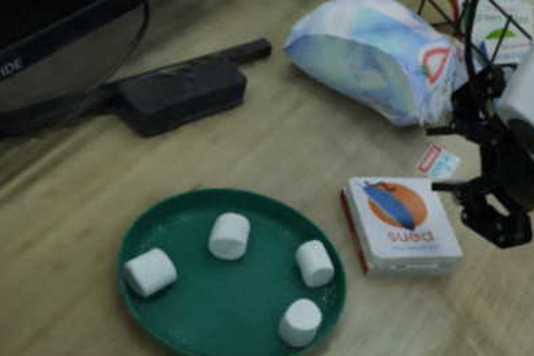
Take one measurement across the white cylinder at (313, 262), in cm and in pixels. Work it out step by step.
Real size ≈ 3.9 cm
Edge pixels: (306, 242), (322, 284)
Size in the image = √((322 − 306)² + (284 − 242)²) = 45 px
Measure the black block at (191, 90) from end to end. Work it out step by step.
Real size ≈ 13.0 cm
Edge pixels: (117, 116), (242, 74)
Size in the image = √((242 − 117)² + (116 − 74)²) = 132 px
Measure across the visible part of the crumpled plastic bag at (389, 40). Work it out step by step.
Real size ≈ 10.9 cm
Edge pixels: (355, 99), (408, 8)
Size in the image = √((408 − 355)² + (99 − 8)²) = 105 px
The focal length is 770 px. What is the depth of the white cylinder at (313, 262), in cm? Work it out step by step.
Depth = focal length × real size / size in the image = 770 × 3.9 / 45 = 66.7 cm
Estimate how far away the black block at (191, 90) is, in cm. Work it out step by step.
Depth = focal length × real size / size in the image = 770 × 13.0 / 132 = 75.8 cm
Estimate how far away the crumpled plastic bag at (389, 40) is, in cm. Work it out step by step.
Depth = focal length × real size / size in the image = 770 × 10.9 / 105 = 79.9 cm
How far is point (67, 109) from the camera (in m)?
0.69
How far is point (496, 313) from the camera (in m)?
0.71
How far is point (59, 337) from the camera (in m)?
0.57
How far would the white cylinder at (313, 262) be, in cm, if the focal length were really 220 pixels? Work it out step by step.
Depth = focal length × real size / size in the image = 220 × 3.9 / 45 = 19.1 cm
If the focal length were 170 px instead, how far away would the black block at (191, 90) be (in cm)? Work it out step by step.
Depth = focal length × real size / size in the image = 170 × 13.0 / 132 = 16.7 cm
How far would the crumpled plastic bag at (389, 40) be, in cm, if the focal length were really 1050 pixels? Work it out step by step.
Depth = focal length × real size / size in the image = 1050 × 10.9 / 105 = 109.0 cm
